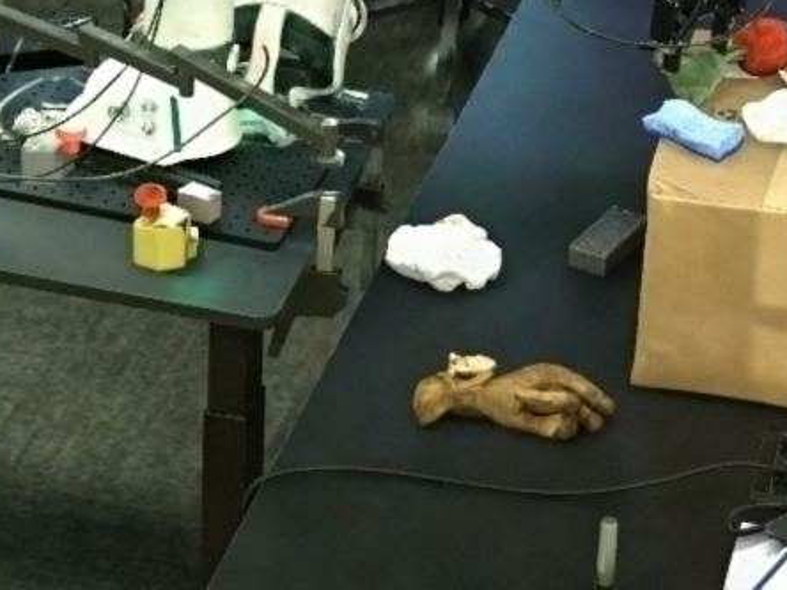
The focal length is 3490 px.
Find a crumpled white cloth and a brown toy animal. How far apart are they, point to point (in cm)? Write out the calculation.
Crumpled white cloth: pixel (438, 247), depth ≈ 434.0 cm
Brown toy animal: pixel (463, 399), depth ≈ 409.4 cm
Difference across the image ≈ 16.4 cm
Depth difference = 434.0 − 409.4 = 24.6 cm
Total distance = √(difference across the image² + depth difference²) = √(16.4² + 24.6²) = 29.6 cm
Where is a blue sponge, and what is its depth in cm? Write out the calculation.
Location: (704, 131)
Opposite edges: (655, 113), (740, 148)
Size in pixels = √((740 − 655)² + (148 − 113)²) = 92 px
Real size ≈ 11.1 cm
Depth = focal length × real size / size in pixels = 3490 × 11.1 / 92 = 421.1 cm
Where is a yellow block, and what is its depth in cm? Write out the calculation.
Location: (169, 240)
Opposite edges: (165, 191), (165, 270)
Size in pixels = 270 − 191 = 79 px
Real size ≈ 9.5 cm
Depth = focal length × real size / size in pixels = 3490 × 9.5 / 79 = 419.7 cm
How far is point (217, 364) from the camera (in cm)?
446.9
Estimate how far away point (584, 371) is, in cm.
421.4
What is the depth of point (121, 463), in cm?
532.6
